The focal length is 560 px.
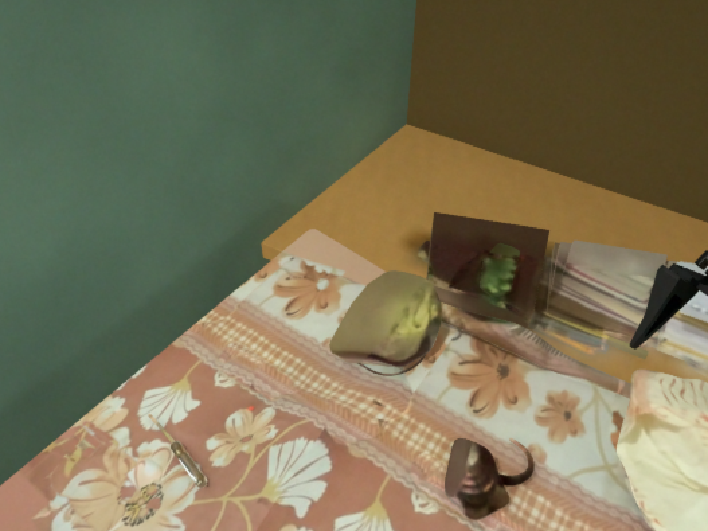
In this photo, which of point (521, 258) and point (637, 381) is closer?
point (637, 381)

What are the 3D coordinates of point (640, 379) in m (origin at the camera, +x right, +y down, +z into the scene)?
(0.303, 0.121, 0.585)

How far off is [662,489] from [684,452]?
0.05m

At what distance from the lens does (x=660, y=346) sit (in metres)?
1.05

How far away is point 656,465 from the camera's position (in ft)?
1.78

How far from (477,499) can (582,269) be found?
710 millimetres

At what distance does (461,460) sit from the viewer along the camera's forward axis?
1.918 ft

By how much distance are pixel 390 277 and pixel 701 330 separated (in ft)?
2.22

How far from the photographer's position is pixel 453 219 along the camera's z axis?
122.9 cm

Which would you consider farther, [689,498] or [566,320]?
[566,320]

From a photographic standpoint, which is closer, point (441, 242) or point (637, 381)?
point (637, 381)

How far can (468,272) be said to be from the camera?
3.629ft

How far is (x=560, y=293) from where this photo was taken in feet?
3.66

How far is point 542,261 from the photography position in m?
1.13

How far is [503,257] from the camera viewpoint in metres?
1.08

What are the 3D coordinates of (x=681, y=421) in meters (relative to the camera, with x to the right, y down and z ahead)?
(0.319, 0.151, 0.537)

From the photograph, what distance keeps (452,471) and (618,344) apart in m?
0.62
